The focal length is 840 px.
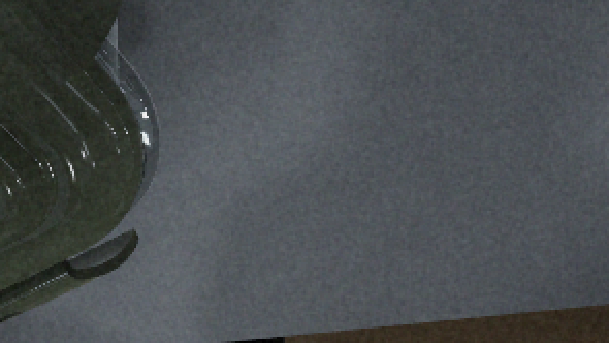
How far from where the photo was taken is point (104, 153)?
119 millimetres

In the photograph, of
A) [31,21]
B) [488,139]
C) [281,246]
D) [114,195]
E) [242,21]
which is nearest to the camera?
[31,21]

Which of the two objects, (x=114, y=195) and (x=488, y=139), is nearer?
(x=114, y=195)

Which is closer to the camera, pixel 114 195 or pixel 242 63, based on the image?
pixel 114 195

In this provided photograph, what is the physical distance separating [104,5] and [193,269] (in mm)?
111

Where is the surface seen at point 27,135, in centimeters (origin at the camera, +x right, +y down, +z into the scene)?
(-3.8, -0.5, 11.3)

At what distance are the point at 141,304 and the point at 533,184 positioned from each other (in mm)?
104

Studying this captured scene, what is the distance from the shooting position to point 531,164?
196 millimetres

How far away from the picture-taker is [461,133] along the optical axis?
189 millimetres

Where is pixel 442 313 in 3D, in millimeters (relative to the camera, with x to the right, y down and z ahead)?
(37, 38, 228)

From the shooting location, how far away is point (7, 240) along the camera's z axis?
0.414ft

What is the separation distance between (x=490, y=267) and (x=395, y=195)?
3.6cm

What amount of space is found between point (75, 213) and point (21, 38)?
2.9cm

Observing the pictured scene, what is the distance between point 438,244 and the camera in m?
0.212

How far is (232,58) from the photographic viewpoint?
17.4 centimetres

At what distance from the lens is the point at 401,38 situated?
173 mm

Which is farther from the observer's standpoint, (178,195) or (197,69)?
(178,195)

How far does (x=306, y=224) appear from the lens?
0.675 ft

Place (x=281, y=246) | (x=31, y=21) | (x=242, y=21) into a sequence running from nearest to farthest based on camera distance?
(x=31, y=21), (x=242, y=21), (x=281, y=246)

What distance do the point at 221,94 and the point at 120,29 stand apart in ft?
0.084

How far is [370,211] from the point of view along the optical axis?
20.4cm

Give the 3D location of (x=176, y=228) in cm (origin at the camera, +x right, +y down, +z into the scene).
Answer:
(-3.1, 1.4, 20.5)

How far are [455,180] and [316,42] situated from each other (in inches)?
1.97
